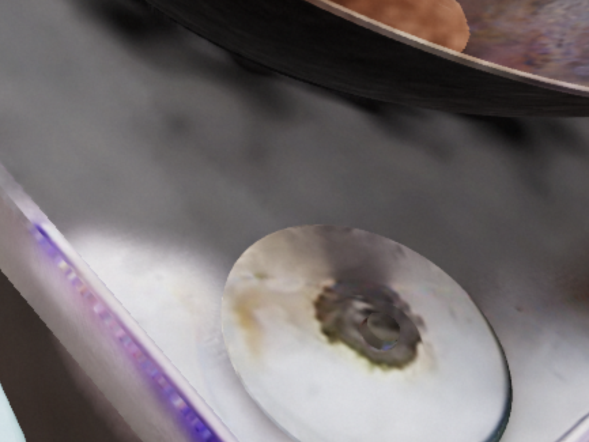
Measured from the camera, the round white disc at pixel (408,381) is 39.5 cm away.
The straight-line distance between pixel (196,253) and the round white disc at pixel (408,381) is 8.8 cm.
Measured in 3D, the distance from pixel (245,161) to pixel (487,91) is 10.1 cm.
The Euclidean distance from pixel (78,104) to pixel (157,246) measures 7.1 cm.
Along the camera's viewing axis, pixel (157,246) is 41.2 cm out.
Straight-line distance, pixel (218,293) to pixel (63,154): 7.7 cm.
